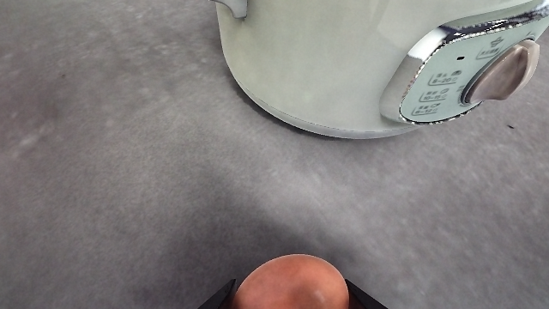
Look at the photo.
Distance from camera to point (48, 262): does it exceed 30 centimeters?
no

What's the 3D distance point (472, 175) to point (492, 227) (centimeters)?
I get 4.4 centimeters.

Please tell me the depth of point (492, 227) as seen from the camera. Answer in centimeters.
About 17.3 centimeters.

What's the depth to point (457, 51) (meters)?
About 0.112 meters from the camera.

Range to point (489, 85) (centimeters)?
That's 13.2 centimeters.

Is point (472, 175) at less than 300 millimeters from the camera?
yes

